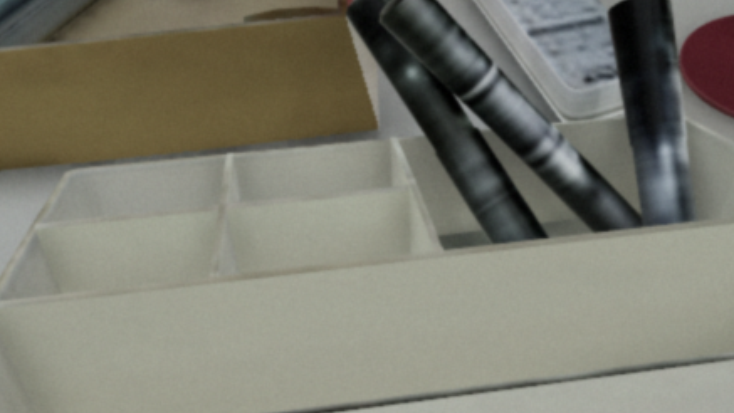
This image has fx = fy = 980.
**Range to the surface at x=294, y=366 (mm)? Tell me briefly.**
About 277 millimetres from the camera.

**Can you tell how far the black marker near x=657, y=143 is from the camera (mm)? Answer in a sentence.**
Its depth is about 334 millimetres.

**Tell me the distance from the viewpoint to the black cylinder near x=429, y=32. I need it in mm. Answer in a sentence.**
I'd estimate 320 millimetres.

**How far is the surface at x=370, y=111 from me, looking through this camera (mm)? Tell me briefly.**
About 436 millimetres from the camera.

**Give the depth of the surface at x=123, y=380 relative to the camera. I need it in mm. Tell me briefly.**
Looks like 273 millimetres.

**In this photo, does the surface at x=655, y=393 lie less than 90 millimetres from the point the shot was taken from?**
no

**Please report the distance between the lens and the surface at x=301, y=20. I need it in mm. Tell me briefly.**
Depth: 387 millimetres.

